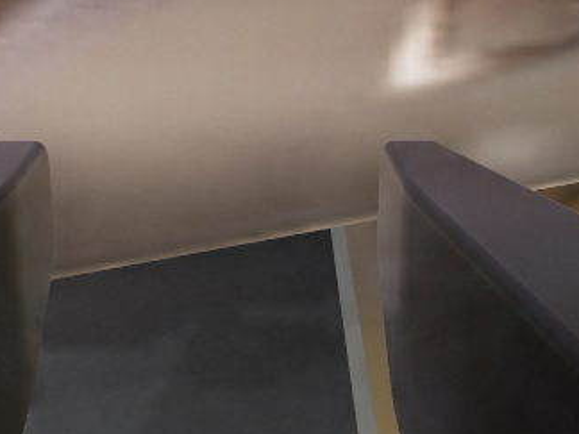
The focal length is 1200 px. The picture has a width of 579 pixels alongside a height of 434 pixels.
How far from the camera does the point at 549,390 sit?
5.7 centimetres

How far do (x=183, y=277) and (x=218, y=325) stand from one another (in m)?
0.033

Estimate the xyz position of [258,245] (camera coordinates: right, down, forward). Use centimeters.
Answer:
(-1.0, 0.9, 38.1)

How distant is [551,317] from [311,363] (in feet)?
0.870

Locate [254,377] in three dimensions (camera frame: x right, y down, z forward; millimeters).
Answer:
(-9, 42, 319)

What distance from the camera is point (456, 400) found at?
0.072m

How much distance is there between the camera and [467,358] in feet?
0.228

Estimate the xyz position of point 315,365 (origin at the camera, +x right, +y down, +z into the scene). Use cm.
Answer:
(0.7, 3.9, 31.9)

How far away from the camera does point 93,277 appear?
0.382m

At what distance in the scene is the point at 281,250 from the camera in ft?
1.231

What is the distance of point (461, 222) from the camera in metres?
0.072

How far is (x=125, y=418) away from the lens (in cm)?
31.4

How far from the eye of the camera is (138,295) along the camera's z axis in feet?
1.206

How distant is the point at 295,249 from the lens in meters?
0.374
